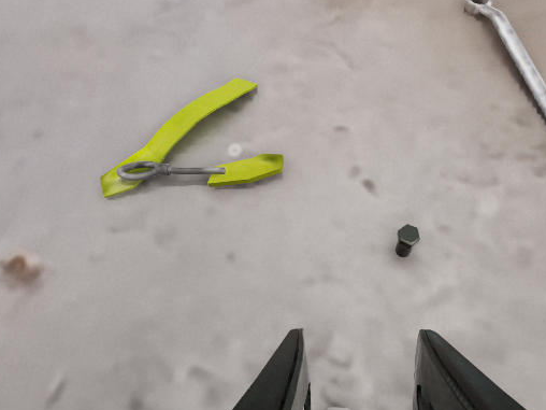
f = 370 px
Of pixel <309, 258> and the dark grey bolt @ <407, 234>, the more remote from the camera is pixel <309, 258>.
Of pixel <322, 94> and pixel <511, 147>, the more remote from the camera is pixel <322, 94>.
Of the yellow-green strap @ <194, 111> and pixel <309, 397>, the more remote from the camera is the yellow-green strap @ <194, 111>.
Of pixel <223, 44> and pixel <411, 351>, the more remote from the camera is pixel <223, 44>.
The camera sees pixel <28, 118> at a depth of 29.2 centimeters.
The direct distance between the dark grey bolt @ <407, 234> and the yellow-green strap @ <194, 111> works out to 15.8 centimeters.
